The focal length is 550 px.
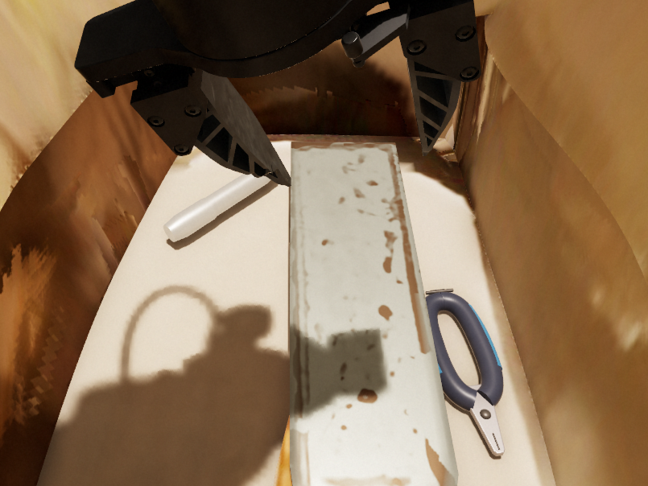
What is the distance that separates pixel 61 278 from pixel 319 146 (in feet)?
0.748

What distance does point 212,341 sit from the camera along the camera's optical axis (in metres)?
0.392

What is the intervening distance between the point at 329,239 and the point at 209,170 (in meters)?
0.180

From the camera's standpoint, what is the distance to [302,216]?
1.368ft

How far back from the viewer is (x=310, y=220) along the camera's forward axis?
16.35 inches

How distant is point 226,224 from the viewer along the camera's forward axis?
1.557ft

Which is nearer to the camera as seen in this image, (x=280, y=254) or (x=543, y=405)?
(x=543, y=405)

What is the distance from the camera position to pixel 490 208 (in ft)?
1.469

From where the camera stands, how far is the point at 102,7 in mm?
373

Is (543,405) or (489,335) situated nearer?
(543,405)

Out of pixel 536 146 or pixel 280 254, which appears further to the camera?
pixel 280 254

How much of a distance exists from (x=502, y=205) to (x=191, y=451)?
279 mm

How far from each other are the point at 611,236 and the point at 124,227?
349mm

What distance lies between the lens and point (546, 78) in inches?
11.96

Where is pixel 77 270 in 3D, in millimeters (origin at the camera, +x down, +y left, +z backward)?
(20, 174, -385)

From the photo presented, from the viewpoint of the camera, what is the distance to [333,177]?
0.445 m

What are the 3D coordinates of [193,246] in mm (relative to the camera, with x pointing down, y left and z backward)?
(3, 108, -456)
